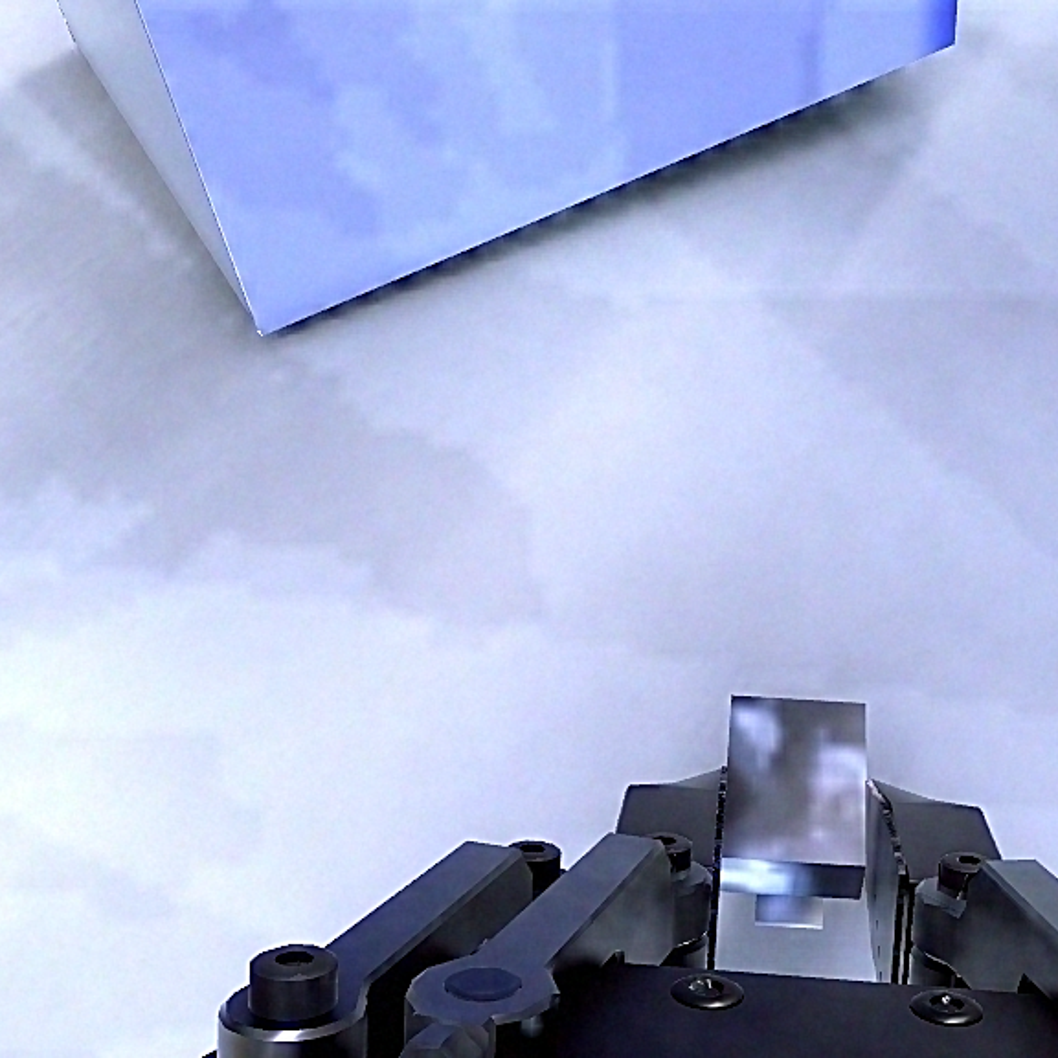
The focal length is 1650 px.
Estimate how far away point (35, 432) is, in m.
0.316
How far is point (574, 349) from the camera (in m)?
0.338
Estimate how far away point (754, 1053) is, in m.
0.125
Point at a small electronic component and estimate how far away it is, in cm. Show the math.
Pixel: (801, 781)
Opposite edges: (789, 927), (802, 699)
Size in the image = sqrt((802 - 789)^2 + (927 - 699)^2) = 228 px
Real size ≈ 3.2 cm
Depth = focal length * real size / size in the image = 1650 * 3.2 / 228 = 23.2 cm
